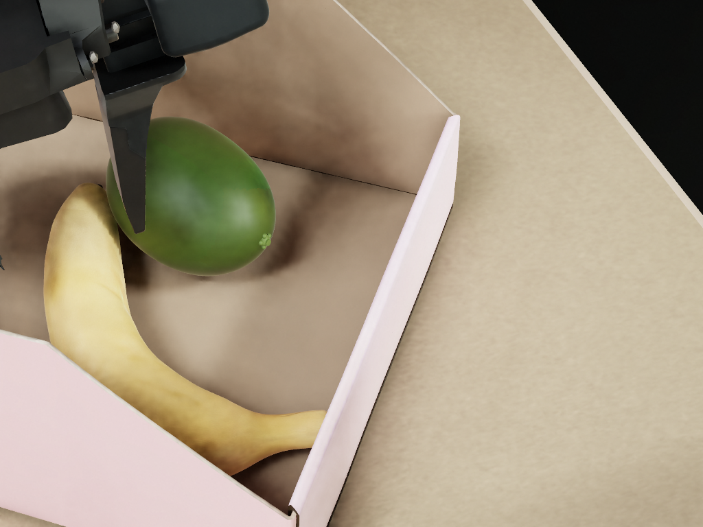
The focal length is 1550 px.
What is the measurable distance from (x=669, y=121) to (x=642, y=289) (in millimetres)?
582

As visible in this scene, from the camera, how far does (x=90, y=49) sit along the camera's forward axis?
455 mm

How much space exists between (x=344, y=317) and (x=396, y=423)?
0.180ft

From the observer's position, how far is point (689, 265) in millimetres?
653

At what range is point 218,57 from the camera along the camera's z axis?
656 mm

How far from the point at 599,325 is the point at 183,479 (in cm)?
20.5

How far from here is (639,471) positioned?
582mm

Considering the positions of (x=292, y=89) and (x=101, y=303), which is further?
(x=292, y=89)

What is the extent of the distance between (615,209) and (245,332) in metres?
0.174

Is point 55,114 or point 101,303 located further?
point 101,303

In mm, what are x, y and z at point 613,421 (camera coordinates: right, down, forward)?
(101, 61, 598)

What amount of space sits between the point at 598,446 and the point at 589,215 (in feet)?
0.403

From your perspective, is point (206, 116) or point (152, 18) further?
point (206, 116)

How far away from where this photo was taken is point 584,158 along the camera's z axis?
2.286 ft

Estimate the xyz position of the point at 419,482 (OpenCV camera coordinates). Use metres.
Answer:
(0.025, 0.082, 0.578)

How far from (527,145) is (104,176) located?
0.190 metres

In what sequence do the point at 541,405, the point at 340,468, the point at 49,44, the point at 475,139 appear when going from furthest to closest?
1. the point at 475,139
2. the point at 541,405
3. the point at 340,468
4. the point at 49,44

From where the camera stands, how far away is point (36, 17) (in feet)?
1.479

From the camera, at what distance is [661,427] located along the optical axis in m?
0.596

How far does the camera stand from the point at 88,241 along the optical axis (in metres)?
0.610

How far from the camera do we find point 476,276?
2.125 feet

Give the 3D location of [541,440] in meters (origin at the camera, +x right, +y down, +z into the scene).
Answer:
(0.073, 0.068, 0.591)

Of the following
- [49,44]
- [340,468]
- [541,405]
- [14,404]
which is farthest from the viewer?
[541,405]
